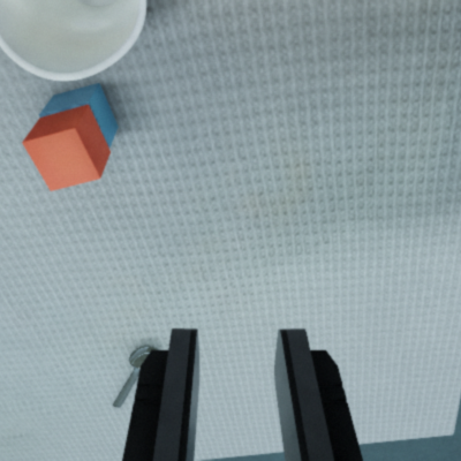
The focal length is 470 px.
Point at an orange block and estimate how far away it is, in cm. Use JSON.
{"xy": [63, 141], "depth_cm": 27.8}
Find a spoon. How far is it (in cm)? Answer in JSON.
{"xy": [136, 363], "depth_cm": 50.6}
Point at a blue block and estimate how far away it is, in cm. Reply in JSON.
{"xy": [100, 101], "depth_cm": 32.1}
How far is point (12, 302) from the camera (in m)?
0.457
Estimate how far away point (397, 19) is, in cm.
30.2
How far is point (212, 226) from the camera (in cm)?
40.2
